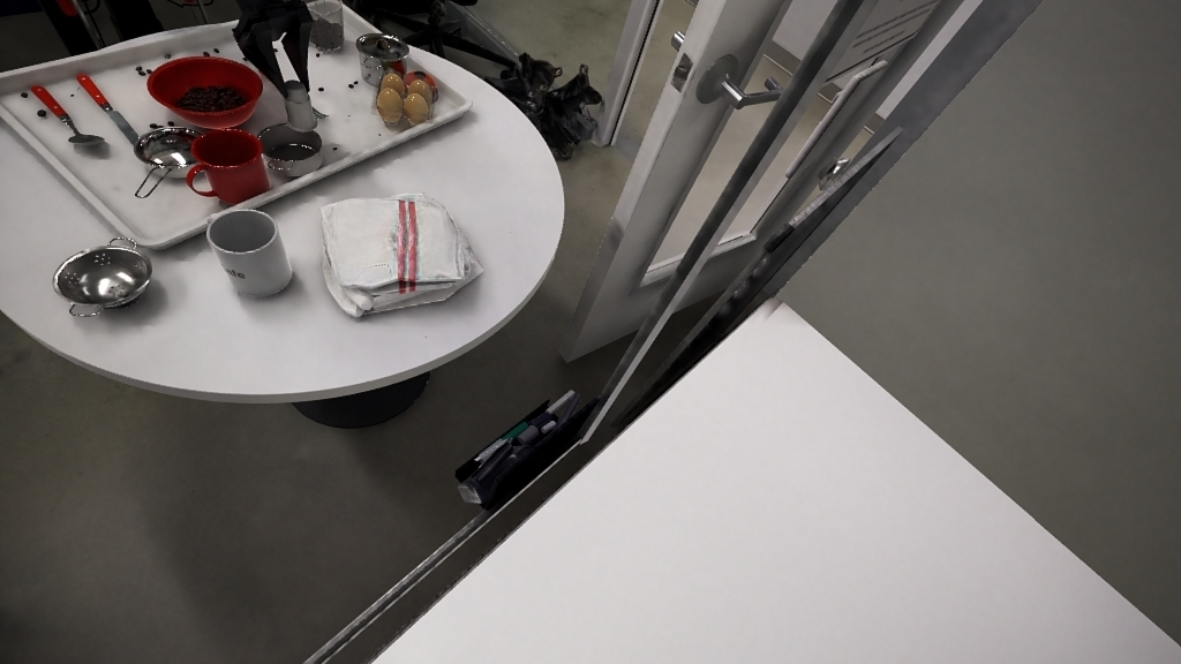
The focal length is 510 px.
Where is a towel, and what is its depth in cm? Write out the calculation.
Location: (411, 258)
Opposite edges: (334, 250), (459, 239)
Apparent size = √((459 - 334)² + (250 - 239)²) = 125 px
Actual size ≈ 18.3 cm
Depth = focal length × actual size / apparent size = 510 × 18.3 / 125 = 74.7 cm
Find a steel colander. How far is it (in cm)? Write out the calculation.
Location: (102, 279)
Opposite edges: (91, 247), (115, 310)
Apparent size = √((115 - 91)² + (310 - 247)²) = 67 px
Actual size ≈ 8.7 cm
Depth = focal length × actual size / apparent size = 510 × 8.7 / 67 = 66.2 cm
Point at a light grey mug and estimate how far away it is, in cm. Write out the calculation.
Location: (254, 232)
Opposite edges: (234, 209), (263, 296)
Apparent size = √((263 - 234)² + (296 - 209)²) = 92 px
Actual size ≈ 12.2 cm
Depth = focal length × actual size / apparent size = 510 × 12.2 / 92 = 67.6 cm
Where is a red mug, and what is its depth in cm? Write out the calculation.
Location: (233, 178)
Opposite edges: (225, 201), (237, 129)
Apparent size = √((237 - 225)² + (201 - 129)²) = 73 px
Actual size ≈ 11.3 cm
Depth = focal length × actual size / apparent size = 510 × 11.3 / 73 = 78.9 cm
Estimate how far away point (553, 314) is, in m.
1.76
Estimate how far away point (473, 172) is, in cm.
100.0
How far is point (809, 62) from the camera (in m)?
0.36
